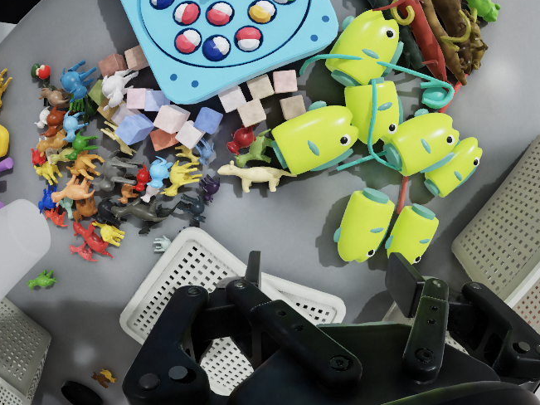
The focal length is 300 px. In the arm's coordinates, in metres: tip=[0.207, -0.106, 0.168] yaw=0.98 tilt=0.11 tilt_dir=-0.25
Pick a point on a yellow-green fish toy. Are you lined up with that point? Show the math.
Yellow-green fish toy: at (362, 217)
Spot straight below the gripper: (299, 190)
Offset right in the picture ≈ 0.057 m
Offset up in the picture ≈ -0.013 m
Picture right, in the arm's axes = (cos(yaw), sin(yaw)) = (cos(0.98), sin(0.98)) = (0.557, 0.830)
Picture up, in the arm's axes = (-sin(yaw), cos(yaw)) = (-0.830, 0.557)
Move = offset right × picture right + offset up × picture up = 0.057 × (0.557, 0.830) + (-0.013) × (-0.830, 0.557) = (0.043, 0.040) m
Target = tip + move = (0.207, -0.106) + (0.043, 0.040) = (0.250, -0.066) m
Distance to move = √(0.043² + 0.040²) = 0.059 m
Lined up (within 0.02 m)? 0.059 ≥ 0.02, so no
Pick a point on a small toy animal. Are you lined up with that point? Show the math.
Small toy animal: at (162, 169)
Spot straight below the gripper: (299, 190)
Offset right in the picture ≈ -0.130 m
Offset up in the picture ≈ 0.031 m
Picture right, in the arm's axes = (cos(yaw), sin(yaw)) = (cos(0.98), sin(0.98)) = (0.557, 0.830)
Picture up, in the arm's axes = (-sin(yaw), cos(yaw)) = (-0.830, 0.557)
Move = offset right × picture right + offset up × picture up = -0.130 × (0.557, 0.830) + 0.031 × (-0.830, 0.557) = (-0.098, -0.091) m
Target = tip + move = (0.207, -0.106) + (-0.098, -0.091) = (0.109, -0.197) m
Distance to move = √((-0.098)² + (-0.091)²) = 0.134 m
Lined up (within 0.02 m)? 0.134 ≥ 0.02, so no
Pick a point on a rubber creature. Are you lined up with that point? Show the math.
Rubber creature: at (454, 64)
Spot straight below the gripper: (299, 190)
Offset right in the picture ≈ 0.149 m
Offset up in the picture ≈ 0.148 m
Picture right, in the arm's axes = (cos(yaw), sin(yaw)) = (cos(0.98), sin(0.98)) = (0.557, 0.830)
Picture up, in the arm's axes = (-sin(yaw), cos(yaw)) = (-0.830, 0.557)
Move = offset right × picture right + offset up × picture up = 0.149 × (0.557, 0.830) + 0.148 × (-0.830, 0.557) = (-0.040, 0.206) m
Target = tip + move = (0.207, -0.106) + (-0.040, 0.206) = (0.167, 0.100) m
Distance to move = √((-0.040)² + 0.206²) = 0.210 m
Lined up (within 0.02 m)? 0.210 ≥ 0.02, so no
